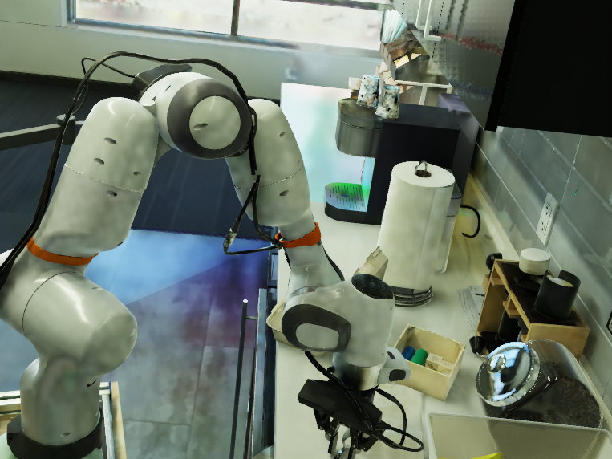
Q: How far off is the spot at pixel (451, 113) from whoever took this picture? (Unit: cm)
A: Roughly 218 centimeters.
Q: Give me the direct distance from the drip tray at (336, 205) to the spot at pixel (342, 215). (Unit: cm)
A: Roughly 4 centimeters.
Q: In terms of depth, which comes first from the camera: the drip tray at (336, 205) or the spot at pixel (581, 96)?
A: The spot at pixel (581, 96).
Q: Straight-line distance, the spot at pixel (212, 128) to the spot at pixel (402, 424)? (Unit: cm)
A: Roughly 76 centimeters.
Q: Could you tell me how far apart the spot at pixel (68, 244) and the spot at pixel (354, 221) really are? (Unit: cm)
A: Roughly 129 centimeters.
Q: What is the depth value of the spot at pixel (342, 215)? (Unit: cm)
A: Roughly 214 centimeters.
